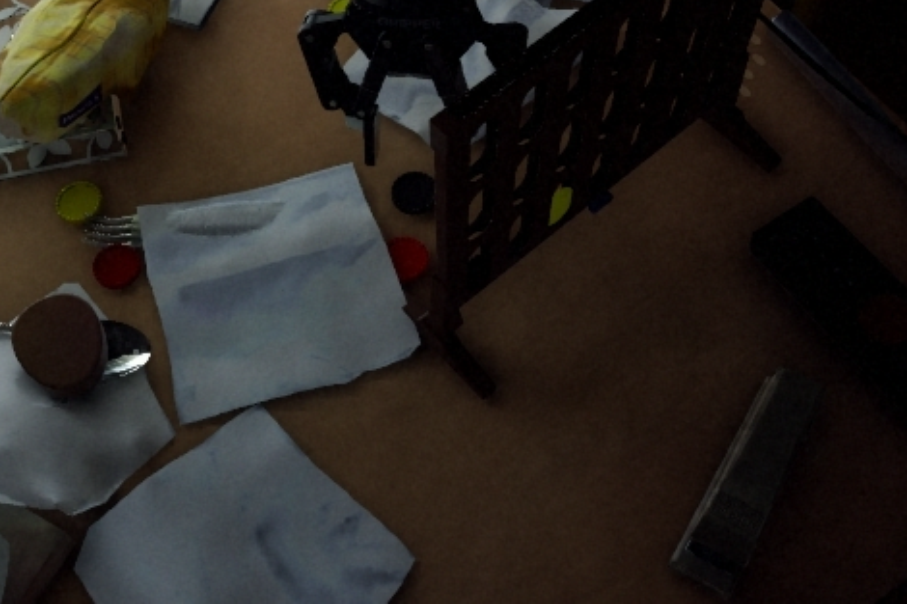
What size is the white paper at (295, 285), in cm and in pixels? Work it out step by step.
Real span ≈ 15.9 cm
Opposite edges: (160, 315), (393, 264)
Span in pixels = √((393 − 160)² + (315 − 264)²) = 239 px
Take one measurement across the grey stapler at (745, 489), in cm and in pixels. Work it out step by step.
Real span ≈ 14.0 cm
Opposite edges: (697, 584), (805, 376)
Span in pixels = √((805 − 697)² + (584 − 376)²) = 234 px
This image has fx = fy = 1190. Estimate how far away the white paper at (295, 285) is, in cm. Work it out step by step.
Distance from the camera = focal length × real span / span in pixels = 1190 × 15.9 / 239 = 79.2 cm
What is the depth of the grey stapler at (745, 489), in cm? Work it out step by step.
Distance from the camera = focal length × real span / span in pixels = 1190 × 14.0 / 234 = 71.2 cm
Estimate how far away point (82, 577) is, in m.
0.72
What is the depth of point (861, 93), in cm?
81.9
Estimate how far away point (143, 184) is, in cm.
85.8
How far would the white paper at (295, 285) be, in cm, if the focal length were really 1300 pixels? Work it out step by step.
Distance from the camera = focal length × real span / span in pixels = 1300 × 15.9 / 239 = 86.5 cm
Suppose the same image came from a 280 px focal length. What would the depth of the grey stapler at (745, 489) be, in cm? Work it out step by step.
Distance from the camera = focal length × real span / span in pixels = 280 × 14.0 / 234 = 16.8 cm
